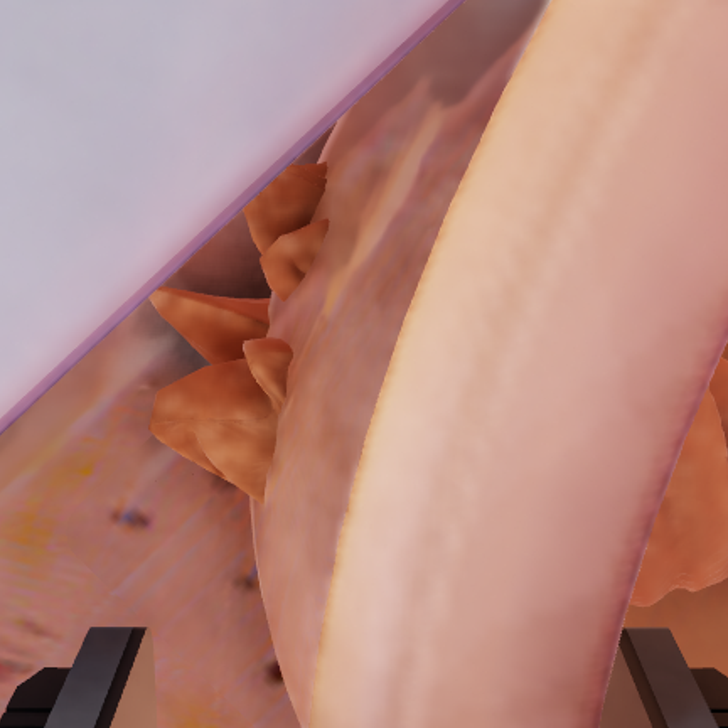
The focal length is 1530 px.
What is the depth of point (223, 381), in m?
0.25
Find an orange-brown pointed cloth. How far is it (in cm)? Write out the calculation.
Position in the image: (238, 422)
Edges: (204, 468), (224, 296)
Span in the image = sqrt((224 - 204)^2 + (468 - 296)^2) = 173 px
Real span: about 3.0 cm
Distance from the camera = focal length * real span / span in the image = 1530 * 3.0 / 173 = 26.5 cm
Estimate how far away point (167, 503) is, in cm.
28.7
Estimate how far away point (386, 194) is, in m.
0.22
